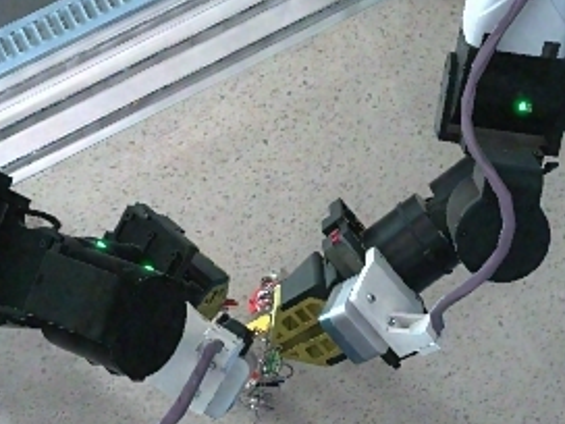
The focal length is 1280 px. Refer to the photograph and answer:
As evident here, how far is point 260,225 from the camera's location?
1.108 m

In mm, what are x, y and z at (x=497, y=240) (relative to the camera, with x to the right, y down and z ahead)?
(128, 17, 766)

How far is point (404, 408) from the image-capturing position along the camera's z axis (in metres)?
1.092

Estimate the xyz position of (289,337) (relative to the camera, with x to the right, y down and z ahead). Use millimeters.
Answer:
(5, 86, 877)

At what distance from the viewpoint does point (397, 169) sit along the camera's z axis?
1120 mm

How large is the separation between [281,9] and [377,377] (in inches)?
13.11

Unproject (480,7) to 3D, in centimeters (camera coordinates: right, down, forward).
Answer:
(12.2, -12.5, 79.1)

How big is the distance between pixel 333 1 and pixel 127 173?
0.779 feet

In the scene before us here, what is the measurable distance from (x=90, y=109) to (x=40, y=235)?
461mm

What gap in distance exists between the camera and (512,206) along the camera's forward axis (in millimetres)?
739

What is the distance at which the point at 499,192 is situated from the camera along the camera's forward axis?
0.741m

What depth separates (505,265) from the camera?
77.0cm

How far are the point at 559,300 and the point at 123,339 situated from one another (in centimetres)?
55.8

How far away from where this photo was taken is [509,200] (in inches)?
29.06

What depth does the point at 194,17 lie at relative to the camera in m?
1.132

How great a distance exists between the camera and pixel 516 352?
3.617 ft

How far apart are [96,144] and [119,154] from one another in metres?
0.022
